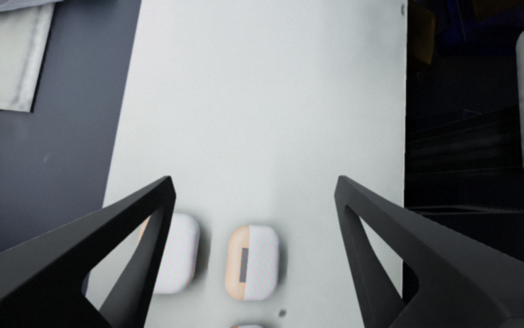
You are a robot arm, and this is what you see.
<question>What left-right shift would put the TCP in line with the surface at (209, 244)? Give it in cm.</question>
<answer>Probably 4.3 centimetres to the left.</answer>
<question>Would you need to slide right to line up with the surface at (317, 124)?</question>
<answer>yes</answer>
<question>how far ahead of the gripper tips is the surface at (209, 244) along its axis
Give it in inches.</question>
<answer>Approximately 1.5 inches.</answer>
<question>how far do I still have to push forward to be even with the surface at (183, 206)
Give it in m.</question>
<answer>Approx. 0.057 metres.</answer>
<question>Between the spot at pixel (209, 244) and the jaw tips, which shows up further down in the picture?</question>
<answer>The spot at pixel (209, 244) is further down in the picture.</answer>
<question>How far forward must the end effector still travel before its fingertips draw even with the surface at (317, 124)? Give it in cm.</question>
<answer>13.5 centimetres.</answer>
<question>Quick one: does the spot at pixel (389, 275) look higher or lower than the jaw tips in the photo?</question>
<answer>The spot at pixel (389, 275) is lower in the photo.</answer>
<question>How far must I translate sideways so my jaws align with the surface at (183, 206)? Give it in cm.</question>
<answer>6.6 centimetres to the left or so.</answer>
